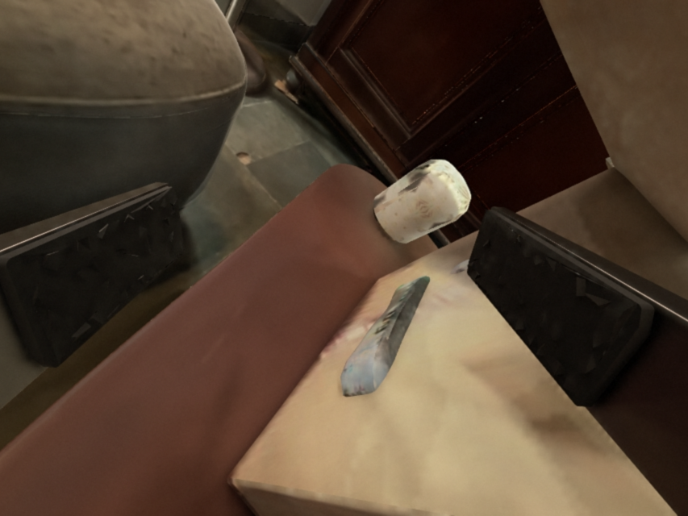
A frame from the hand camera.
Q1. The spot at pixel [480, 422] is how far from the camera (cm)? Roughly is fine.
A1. That's 14 centimetres.

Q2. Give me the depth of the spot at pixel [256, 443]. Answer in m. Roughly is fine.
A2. Depth: 0.25 metres.

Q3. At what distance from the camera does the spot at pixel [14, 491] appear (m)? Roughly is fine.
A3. 0.16 metres.

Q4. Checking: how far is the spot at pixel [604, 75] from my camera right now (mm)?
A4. It's roughly 180 millimetres from the lens.

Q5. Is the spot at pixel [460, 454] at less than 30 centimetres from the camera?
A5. yes

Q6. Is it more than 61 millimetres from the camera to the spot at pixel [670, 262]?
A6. yes

